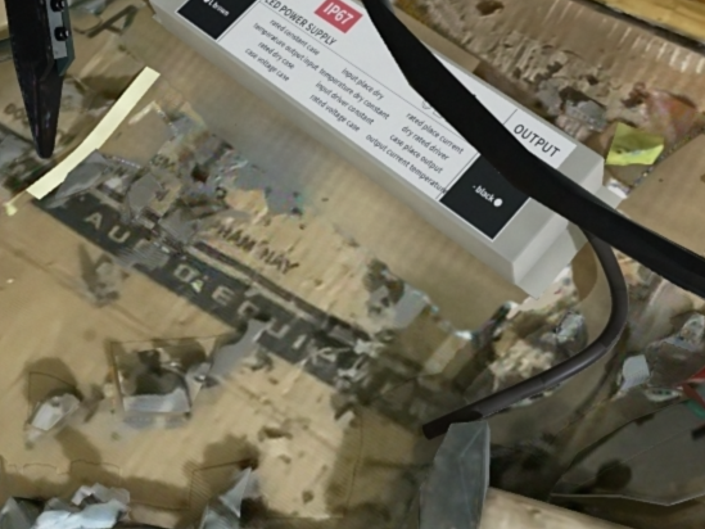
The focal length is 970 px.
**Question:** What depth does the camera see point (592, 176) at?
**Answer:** 16.4 inches

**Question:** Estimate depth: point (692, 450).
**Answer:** 14.9 inches

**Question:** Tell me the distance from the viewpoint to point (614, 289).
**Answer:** 15.9 inches

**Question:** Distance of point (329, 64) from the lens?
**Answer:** 18.1 inches

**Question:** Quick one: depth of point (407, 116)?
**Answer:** 17.4 inches

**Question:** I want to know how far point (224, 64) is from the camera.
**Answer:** 19.3 inches

